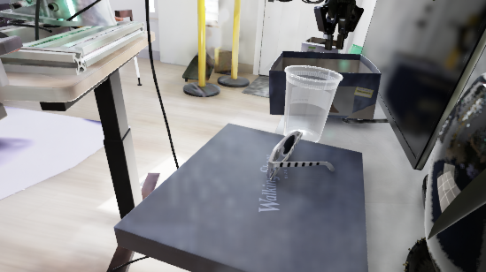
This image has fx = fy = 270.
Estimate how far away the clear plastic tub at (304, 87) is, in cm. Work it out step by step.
Physical span ≈ 9.3 cm
Edges: (285, 97), (330, 107)
Span in pixels = √((330 - 285)² + (107 - 97)²) = 46 px
Distance from the camera = focal length · physical span / span in pixels = 270 · 9.3 / 46 = 54.6 cm
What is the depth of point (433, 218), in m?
0.229
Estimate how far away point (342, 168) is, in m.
0.448
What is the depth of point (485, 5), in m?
0.362
